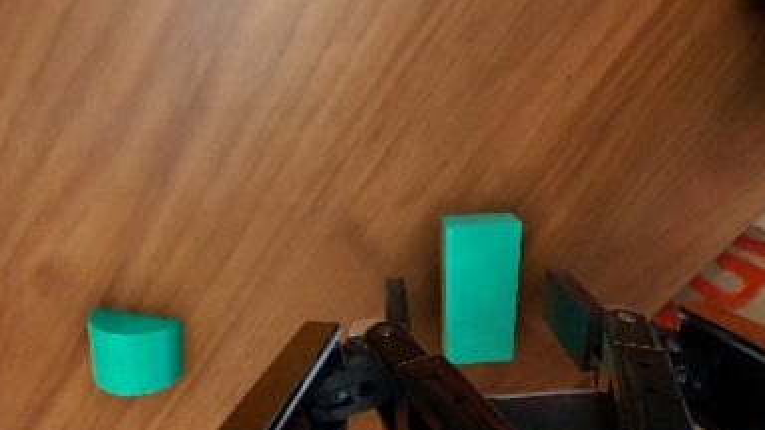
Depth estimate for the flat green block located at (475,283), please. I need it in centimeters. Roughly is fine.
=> About 17 centimeters
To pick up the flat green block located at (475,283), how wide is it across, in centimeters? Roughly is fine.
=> About 3 centimeters
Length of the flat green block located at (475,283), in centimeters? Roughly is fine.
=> About 6 centimeters
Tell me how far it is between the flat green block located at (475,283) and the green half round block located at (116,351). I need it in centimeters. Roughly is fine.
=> About 14 centimeters
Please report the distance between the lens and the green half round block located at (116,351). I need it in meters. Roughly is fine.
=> About 0.17 meters
